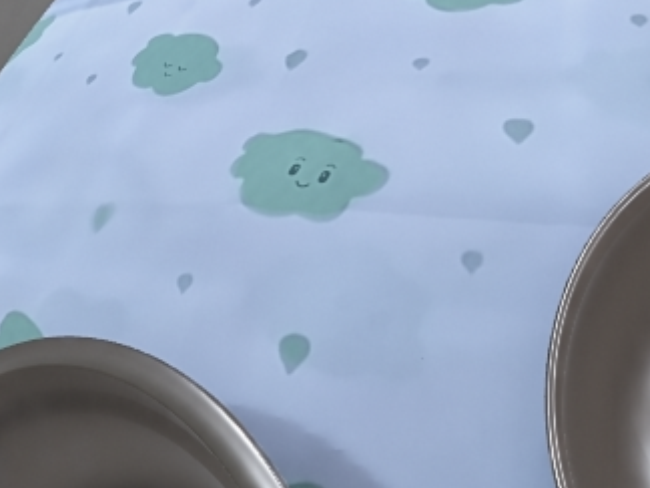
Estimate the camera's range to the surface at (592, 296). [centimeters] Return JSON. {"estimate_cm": 13.5}
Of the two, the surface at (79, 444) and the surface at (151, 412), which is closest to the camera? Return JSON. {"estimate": "surface at (151, 412)"}
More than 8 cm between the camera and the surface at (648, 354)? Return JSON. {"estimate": true}
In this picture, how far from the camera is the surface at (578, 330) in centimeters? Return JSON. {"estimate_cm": 13.3}
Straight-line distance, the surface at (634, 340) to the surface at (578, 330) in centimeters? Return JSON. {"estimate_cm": 2.9}
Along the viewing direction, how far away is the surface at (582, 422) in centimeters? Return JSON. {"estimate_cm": 13.5}
